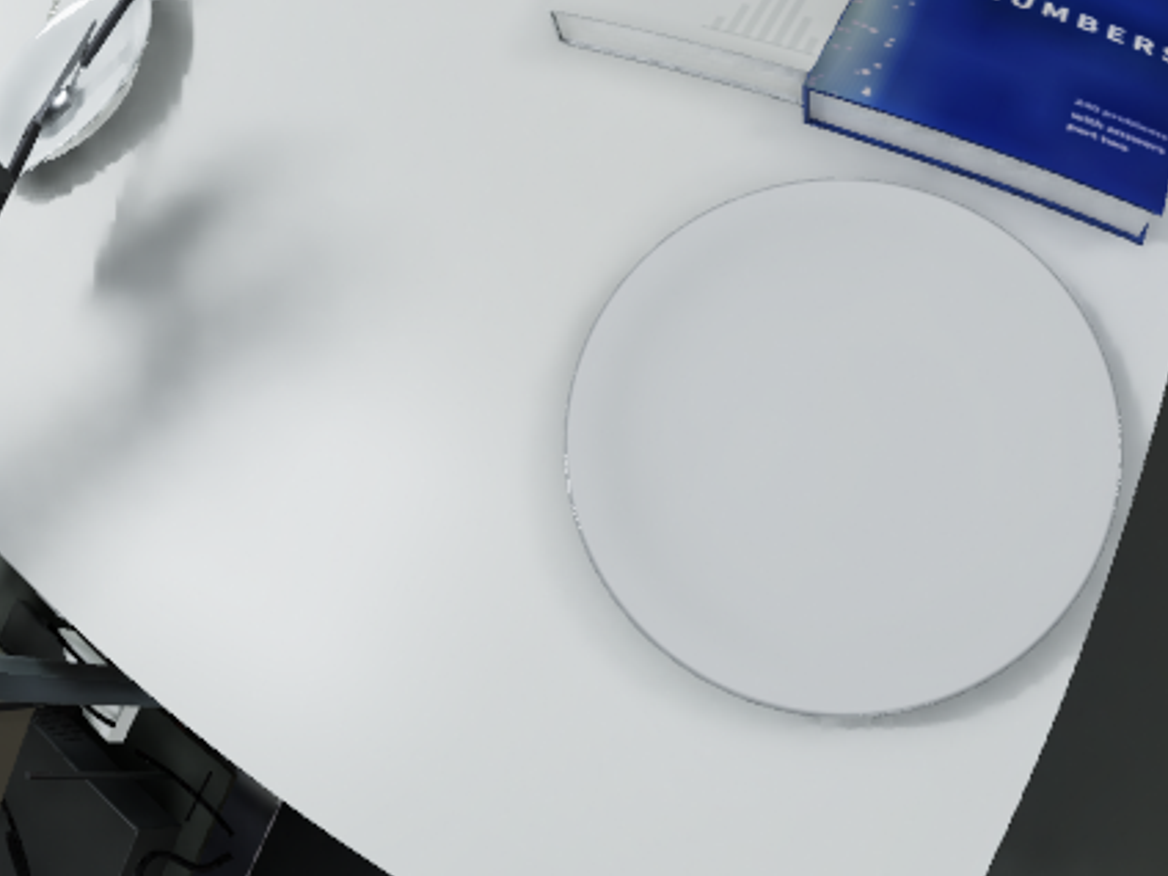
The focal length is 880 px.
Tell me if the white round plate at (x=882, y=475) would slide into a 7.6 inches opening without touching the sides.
No
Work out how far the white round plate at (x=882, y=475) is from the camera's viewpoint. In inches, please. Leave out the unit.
17.0
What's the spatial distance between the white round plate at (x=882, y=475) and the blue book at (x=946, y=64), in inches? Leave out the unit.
9.6
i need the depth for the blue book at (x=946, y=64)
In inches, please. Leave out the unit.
18.4
